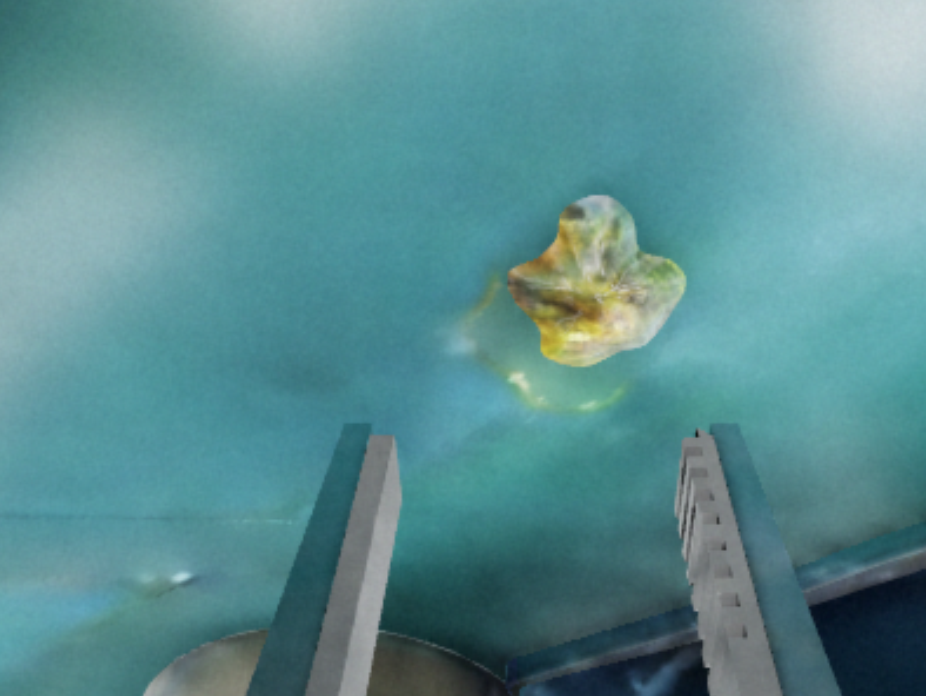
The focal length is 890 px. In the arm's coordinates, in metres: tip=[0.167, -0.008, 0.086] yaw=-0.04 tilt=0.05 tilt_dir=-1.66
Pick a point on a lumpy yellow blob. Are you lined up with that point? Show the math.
Lumpy yellow blob: at (562, 288)
Spot straight below the gripper: (540, 376)
Error right in the image ≈ 0.002 m
Error up in the image ≈ 0.017 m
Image right, in the arm's axes = (cos(yaw), sin(yaw)) = (cos(-0.04), sin(-0.04)) = (0.999, -0.040)
Image up, in the arm's axes = (-sin(yaw), cos(yaw)) = (0.040, 0.999)
Move = error right × image right + error up × image up = 0.002 × (0.999, -0.040) + 0.017 × (0.040, 0.999) = (0.003, 0.017) m
New position = tip + move = (0.167, -0.008) + (0.003, 0.017) = (0.170, 0.009) m
Length of the move = √(0.003² + 0.017²) = 0.017 m
Lined up (within 0.02 m)? 0.017 < 0.02, so yes
